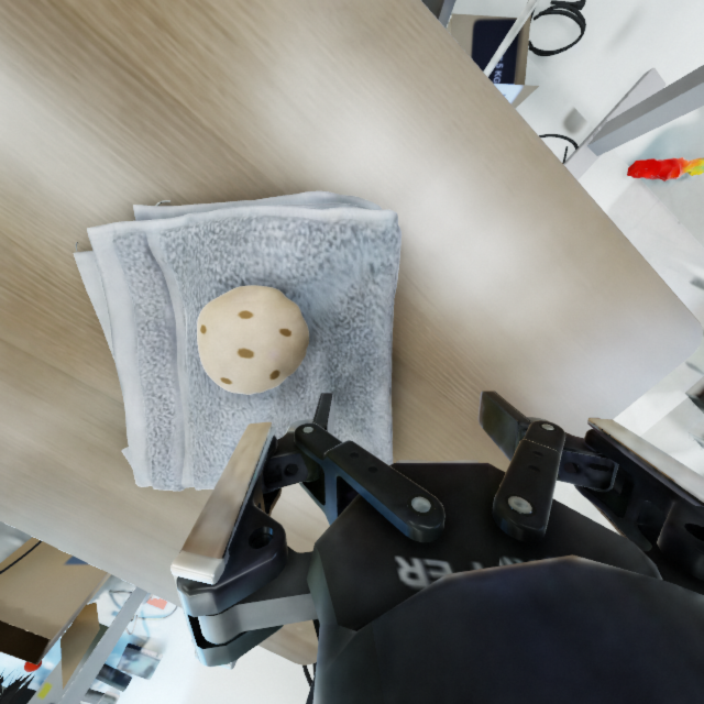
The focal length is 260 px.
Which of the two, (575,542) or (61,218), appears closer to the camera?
(575,542)

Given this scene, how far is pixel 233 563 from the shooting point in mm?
60

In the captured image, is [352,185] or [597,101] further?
[597,101]

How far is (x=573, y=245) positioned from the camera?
15.5 centimetres

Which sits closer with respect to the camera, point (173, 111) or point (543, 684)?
point (543, 684)

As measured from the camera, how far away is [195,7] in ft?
0.411

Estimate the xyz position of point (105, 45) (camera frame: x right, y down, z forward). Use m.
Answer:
(-0.121, -0.150, 0.129)

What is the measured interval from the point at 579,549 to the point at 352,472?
0.058m

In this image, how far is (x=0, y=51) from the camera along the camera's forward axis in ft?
0.426

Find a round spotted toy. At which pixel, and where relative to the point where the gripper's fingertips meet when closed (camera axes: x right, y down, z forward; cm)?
(243, 333), offset (-7.9, -3.6, -5.9)

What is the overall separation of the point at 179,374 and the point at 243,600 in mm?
135

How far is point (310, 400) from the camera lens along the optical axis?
0.555ft

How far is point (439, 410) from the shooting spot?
18.6cm

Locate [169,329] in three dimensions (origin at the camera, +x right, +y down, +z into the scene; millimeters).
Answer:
(-107, -13, 154)

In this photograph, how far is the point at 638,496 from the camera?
0.282 ft

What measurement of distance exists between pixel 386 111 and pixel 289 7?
0.063m

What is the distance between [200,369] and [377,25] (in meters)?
0.194

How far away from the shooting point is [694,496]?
0.071 metres
